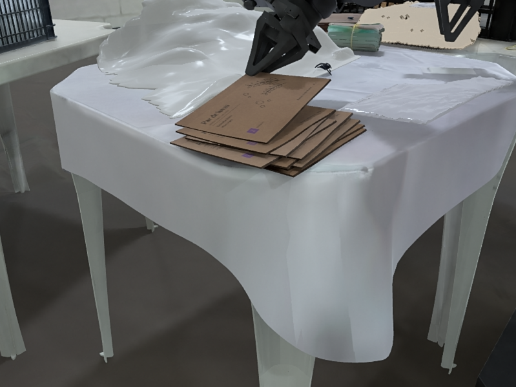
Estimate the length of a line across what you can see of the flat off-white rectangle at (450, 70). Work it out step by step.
Real size ≈ 8.7 cm
Edge pixels: (421, 70), (474, 71)
Size in pixels = sqrt((474 - 421)^2 + (71 - 70)^2) = 53 px
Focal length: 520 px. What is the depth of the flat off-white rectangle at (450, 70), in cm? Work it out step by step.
Distance from the camera = focal length * real size / size in pixels = 520 * 8.7 / 53 = 85.4 cm
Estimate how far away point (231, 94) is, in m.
0.688
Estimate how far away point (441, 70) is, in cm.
90.0
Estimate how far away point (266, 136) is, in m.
0.582
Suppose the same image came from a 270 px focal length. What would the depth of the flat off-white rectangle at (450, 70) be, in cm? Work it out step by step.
Distance from the camera = focal length * real size / size in pixels = 270 * 8.7 / 53 = 44.3 cm
